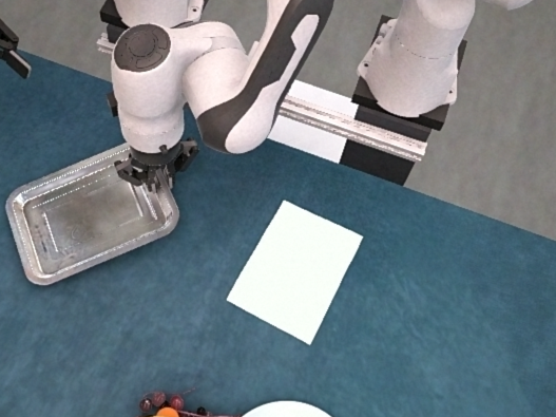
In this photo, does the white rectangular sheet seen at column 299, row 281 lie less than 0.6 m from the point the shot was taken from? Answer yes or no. No
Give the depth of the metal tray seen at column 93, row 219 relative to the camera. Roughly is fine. 1.17 m
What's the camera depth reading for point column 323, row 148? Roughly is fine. 1.99 m
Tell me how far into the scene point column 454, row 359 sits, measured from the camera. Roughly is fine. 1.15 m
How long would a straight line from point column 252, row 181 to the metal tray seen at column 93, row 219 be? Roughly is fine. 0.28 m
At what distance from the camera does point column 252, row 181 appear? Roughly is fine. 1.26 m
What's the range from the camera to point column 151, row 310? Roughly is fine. 1.13 m
